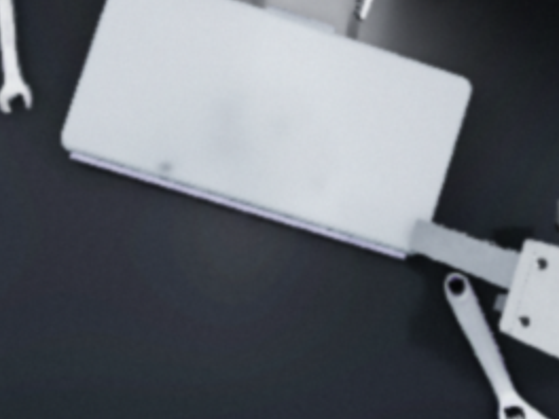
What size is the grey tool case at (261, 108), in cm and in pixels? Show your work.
Physical size: about 23.6 cm
Edges: (89, 56), (448, 165)
Apparent size = sqrt((448 - 89)^2 + (165 - 56)^2) = 375 px
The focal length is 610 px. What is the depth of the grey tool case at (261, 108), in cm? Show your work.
Depth = focal length * physical size / apparent size = 610 * 23.6 / 375 = 38.4 cm
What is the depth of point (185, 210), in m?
0.42
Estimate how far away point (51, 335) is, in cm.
40.6
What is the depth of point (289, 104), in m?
0.39
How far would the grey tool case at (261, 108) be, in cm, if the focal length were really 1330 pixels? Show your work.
Depth = focal length * physical size / apparent size = 1330 * 23.6 / 375 = 83.7 cm
